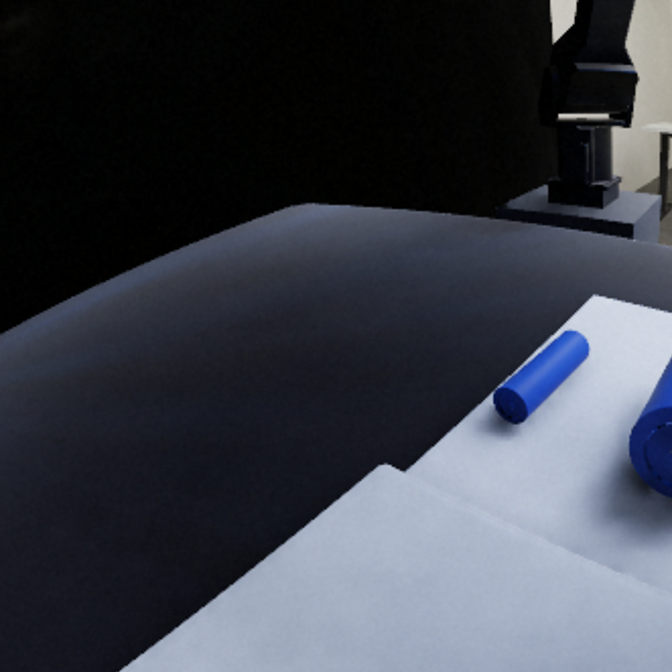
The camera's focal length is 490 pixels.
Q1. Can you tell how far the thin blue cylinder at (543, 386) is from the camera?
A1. 15.6 cm

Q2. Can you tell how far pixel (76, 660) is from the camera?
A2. 11.0 cm

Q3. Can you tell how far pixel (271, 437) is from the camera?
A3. 19.1 cm

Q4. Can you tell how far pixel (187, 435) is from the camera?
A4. 20.3 cm

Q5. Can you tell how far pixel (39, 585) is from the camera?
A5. 13.7 cm

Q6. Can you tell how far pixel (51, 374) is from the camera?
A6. 29.4 cm

